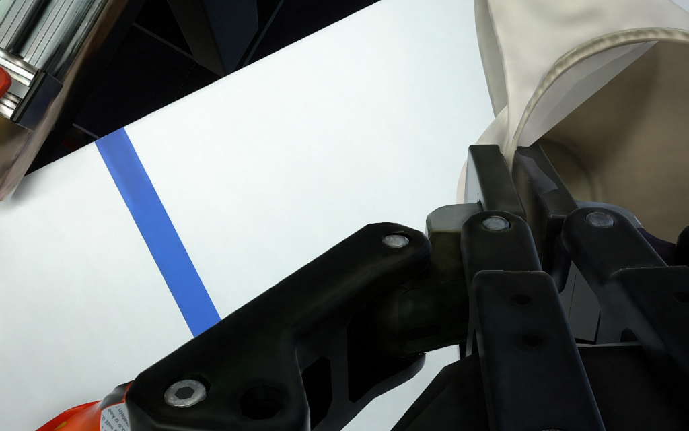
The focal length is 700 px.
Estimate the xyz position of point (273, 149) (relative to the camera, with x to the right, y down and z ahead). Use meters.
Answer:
(-0.054, -0.049, 0.527)

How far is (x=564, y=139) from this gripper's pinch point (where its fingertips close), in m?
0.104

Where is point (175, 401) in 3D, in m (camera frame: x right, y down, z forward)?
(-0.021, 0.023, 0.086)

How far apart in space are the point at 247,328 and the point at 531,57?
0.101 m

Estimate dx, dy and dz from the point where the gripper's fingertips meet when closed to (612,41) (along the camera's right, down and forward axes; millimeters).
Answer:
(25, -33, -8)

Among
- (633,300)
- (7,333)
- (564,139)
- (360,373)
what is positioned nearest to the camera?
(633,300)

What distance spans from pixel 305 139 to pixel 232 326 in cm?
43.7

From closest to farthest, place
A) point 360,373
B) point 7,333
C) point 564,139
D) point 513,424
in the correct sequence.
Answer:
point 513,424 → point 360,373 → point 564,139 → point 7,333

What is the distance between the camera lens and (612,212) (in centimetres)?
12.8

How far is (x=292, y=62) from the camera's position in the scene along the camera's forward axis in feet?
1.741

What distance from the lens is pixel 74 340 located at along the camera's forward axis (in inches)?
20.07

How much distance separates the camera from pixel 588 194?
0.862 feet

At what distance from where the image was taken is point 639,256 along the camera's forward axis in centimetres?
11.3

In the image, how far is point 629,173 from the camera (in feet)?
0.803

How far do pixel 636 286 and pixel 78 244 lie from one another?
476 mm

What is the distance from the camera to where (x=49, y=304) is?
50.9cm

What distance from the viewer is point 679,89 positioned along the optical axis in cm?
19.0

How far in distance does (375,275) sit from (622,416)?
0.042 m

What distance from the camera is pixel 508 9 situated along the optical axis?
17.1cm

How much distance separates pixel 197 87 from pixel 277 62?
67.0 centimetres

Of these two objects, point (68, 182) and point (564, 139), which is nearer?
point (564, 139)

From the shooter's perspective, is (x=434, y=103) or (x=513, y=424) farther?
(x=434, y=103)

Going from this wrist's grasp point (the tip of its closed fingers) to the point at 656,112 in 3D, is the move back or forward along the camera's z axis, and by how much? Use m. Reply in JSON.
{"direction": "forward", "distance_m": 0.038}

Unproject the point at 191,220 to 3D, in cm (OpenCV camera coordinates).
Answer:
(-11.4, 0.4, 52.0)

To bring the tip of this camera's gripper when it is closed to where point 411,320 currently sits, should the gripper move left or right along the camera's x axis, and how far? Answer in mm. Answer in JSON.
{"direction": "left", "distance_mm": 26}

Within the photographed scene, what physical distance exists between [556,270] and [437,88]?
42.3cm

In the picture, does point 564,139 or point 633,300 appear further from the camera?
point 564,139
